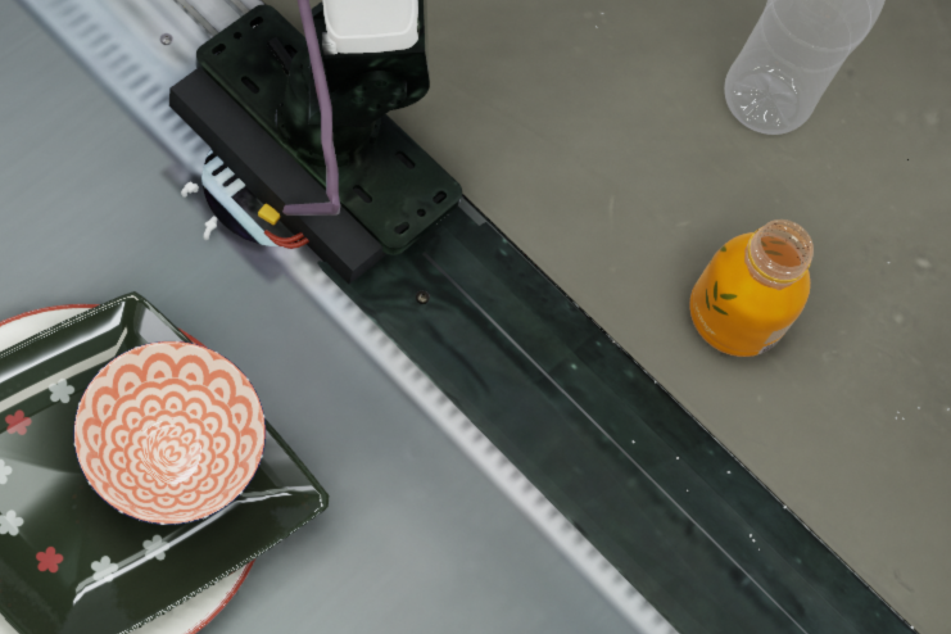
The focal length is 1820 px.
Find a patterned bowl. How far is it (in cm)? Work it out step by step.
Position in the image: (131, 425)
Endpoints: (73, 433), (265, 433)
Size in pixels = 265 - 73 = 192 px
Physical size ~ 11.1 cm
Distance = focal length * physical size / size in pixels = 1820 * 11.1 / 192 = 105.2 cm
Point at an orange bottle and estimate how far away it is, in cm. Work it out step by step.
Position in the image: (733, 281)
Endpoints: (715, 255), (797, 316)
Size in pixels = sqrt((797 - 715)**2 + (316 - 255)**2) = 102 px
Physical size ~ 6.4 cm
Distance = focal length * physical size / size in pixels = 1820 * 6.4 / 102 = 114.2 cm
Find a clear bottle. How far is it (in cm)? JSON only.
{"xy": [792, 81], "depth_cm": 122.9}
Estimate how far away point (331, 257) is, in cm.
119.4
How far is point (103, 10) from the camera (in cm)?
129.3
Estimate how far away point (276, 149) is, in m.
1.222
